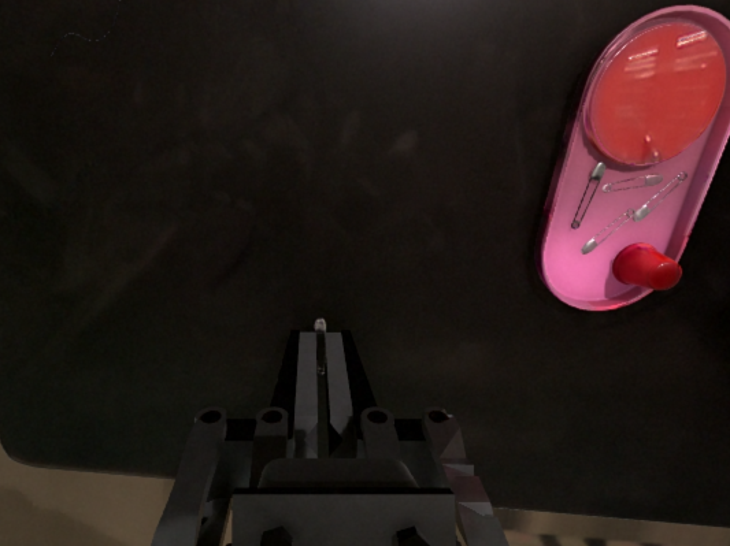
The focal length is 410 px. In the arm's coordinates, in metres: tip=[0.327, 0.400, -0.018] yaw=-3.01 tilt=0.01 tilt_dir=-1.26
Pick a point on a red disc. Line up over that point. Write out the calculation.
Red disc: at (637, 103)
Where the gripper would land: (319, 333)
Offset right in the image ≈ 0.129 m
Offset up in the image ≈ 0.107 m
Image right, in the arm's axes = (cos(yaw), sin(yaw)) = (cos(-3.01), sin(-3.01)) = (-0.991, -0.131)
Image up, in the arm's axes = (-sin(yaw), cos(yaw)) = (0.131, -0.991)
Move = offset right × image right + offset up × image up = 0.129 × (-0.991, -0.131) + 0.107 × (0.131, -0.991) = (-0.114, -0.123) m
Goal = tip + move = (0.327, 0.400) + (-0.114, -0.123) = (0.213, 0.277) m
Length of the move = √((-0.114)² + (-0.123)²) = 0.168 m
Lined up before moving (within 0.02 m)? 0.168 ≥ 0.02, so no
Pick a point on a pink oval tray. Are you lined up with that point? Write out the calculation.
Pink oval tray: at (577, 283)
Where the gripper would land: (319, 333)
Offset right in the image ≈ 0.125 m
Offset up in the image ≈ 0.028 m
Image right, in the arm's axes = (cos(yaw), sin(yaw)) = (cos(-3.01), sin(-3.01)) = (-0.991, -0.131)
Image up, in the arm's axes = (-sin(yaw), cos(yaw)) = (0.131, -0.991)
Move = offset right × image right + offset up × image up = 0.125 × (-0.991, -0.131) + 0.028 × (0.131, -0.991) = (-0.120, -0.044) m
Goal = tip + move = (0.327, 0.400) + (-0.120, -0.044) = (0.207, 0.356) m
Length of the move = √((-0.120)² + (-0.044)²) = 0.128 m
Lined up (within 0.02 m)? 0.128 ≥ 0.02, so no
